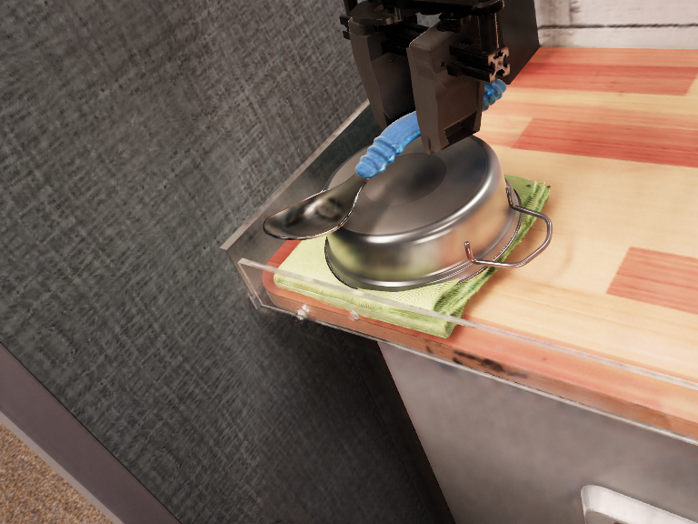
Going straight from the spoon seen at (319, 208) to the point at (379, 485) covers 12.6 in.
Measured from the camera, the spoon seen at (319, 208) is 11.9 in away.
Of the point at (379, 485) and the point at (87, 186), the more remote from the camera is the point at (379, 485).
